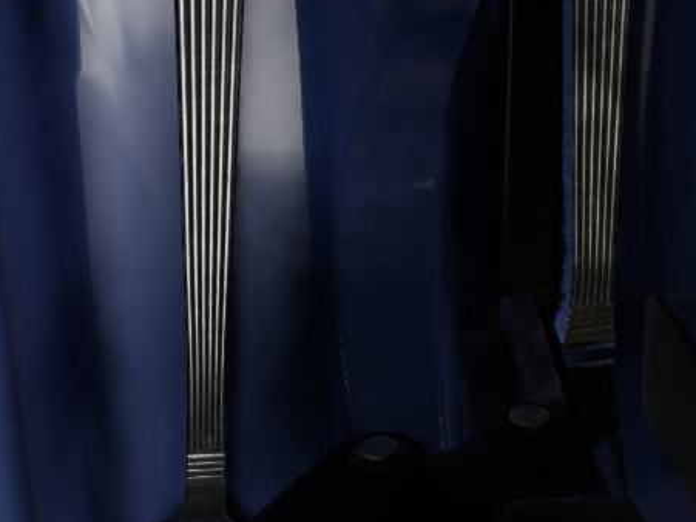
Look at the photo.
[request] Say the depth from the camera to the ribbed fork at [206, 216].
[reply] 6.9 inches
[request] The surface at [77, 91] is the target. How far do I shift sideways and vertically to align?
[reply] 3.4 inches to the left and 1.6 inches up
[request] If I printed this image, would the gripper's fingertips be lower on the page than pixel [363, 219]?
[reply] yes
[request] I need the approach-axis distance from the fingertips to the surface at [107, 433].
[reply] 0.6 inches
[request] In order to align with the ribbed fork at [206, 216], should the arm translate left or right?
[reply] left
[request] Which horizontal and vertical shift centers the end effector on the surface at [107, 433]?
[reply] 3.5 inches to the left and 1.0 inches down
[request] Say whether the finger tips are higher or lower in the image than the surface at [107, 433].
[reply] higher
